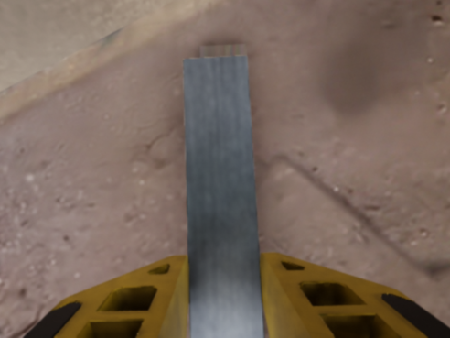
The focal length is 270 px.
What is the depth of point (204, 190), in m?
0.094
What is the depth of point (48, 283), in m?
0.130
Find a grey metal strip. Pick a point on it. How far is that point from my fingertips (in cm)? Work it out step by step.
Where the fingertips would meet: at (224, 267), depth ~ 9.1 cm
Grey metal strip: at (230, 272), depth ~ 9.0 cm
Forward = object depth - fingertip depth = 9.0 - 9.1 = -0.1 cm
Right of the fingertips ~ 0.2 cm
Down from the fingertips ~ 0.1 cm
Distance = sqrt(forward**2 + right**2 + down**2) = sqrt((-0.1)**2 + 0.2**2 + 0.1**2) = 0.2 cm
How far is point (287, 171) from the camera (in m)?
0.136
